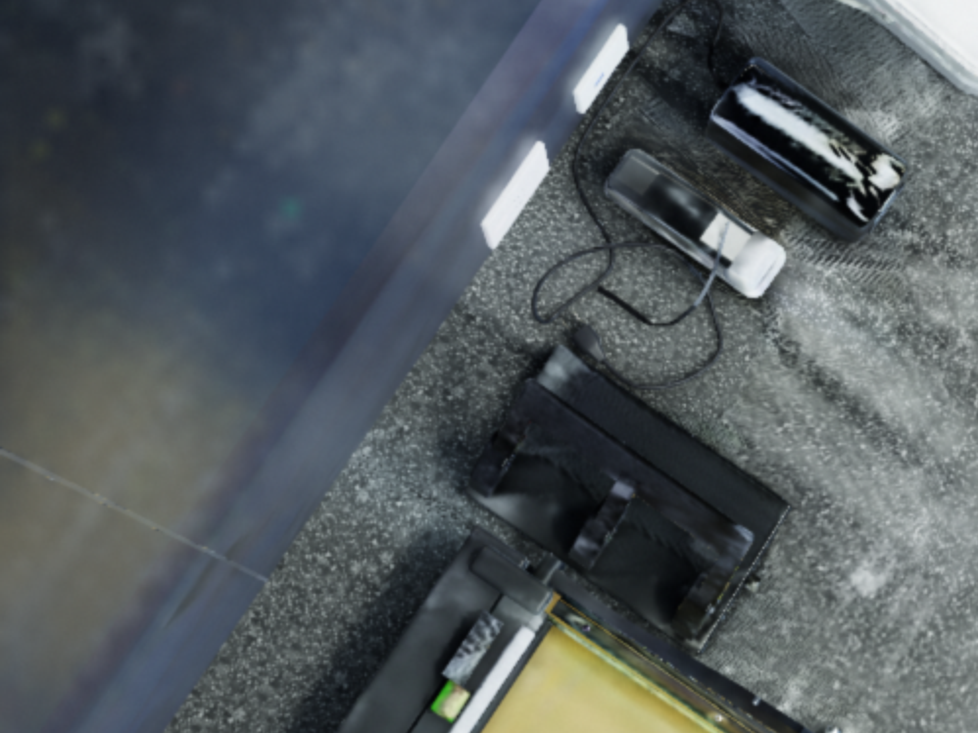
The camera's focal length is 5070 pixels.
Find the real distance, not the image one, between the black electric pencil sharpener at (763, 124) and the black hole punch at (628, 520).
About 36 centimetres, straight-line.
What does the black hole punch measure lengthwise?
around 27 centimetres
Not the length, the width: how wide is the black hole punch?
I'd say 15 centimetres.
